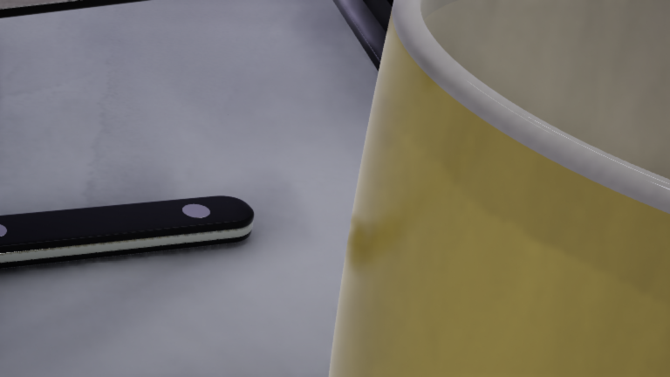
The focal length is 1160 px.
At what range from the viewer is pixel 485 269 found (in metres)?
0.102

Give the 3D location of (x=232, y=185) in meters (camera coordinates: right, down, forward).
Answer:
(-0.026, -0.001, 0.291)

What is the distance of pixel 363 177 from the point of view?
0.410ft

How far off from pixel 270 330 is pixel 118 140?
0.286ft

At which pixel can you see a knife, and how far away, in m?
(158,234), 0.253 m

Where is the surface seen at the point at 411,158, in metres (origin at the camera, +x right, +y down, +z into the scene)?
(0.007, -0.003, 0.110)

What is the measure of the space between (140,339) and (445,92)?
139 mm

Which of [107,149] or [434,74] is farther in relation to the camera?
[107,149]

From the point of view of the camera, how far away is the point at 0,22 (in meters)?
0.358

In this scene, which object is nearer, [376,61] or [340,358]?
[340,358]

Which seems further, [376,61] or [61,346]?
[376,61]

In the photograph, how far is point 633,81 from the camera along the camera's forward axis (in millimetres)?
163

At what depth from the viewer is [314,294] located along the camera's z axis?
253 millimetres

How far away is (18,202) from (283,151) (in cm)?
7.6

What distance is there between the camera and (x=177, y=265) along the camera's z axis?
0.833 feet

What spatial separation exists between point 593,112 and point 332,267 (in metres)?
0.110

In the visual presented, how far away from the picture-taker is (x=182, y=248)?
0.258 meters

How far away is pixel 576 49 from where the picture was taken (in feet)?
0.523
